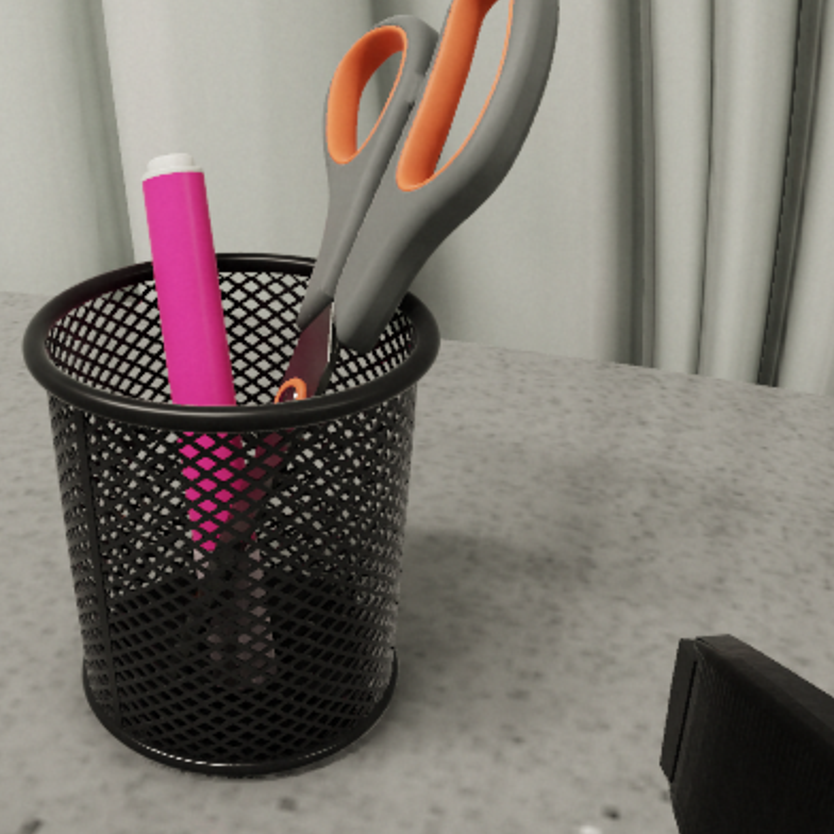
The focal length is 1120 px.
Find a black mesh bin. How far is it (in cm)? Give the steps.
Position in the image: (313, 707)
Endpoints: (230, 253), (230, 776)
Size in pixels = 776 − 253 = 523 px
Physical size ≈ 13.1 cm
Distance from the camera = focal length × physical size / size in pixels = 1120 × 13.1 / 523 = 28.1 cm
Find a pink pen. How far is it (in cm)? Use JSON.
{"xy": [171, 203], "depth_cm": 26.2}
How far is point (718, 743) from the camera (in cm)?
11.2
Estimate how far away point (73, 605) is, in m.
0.321
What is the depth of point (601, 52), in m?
0.447
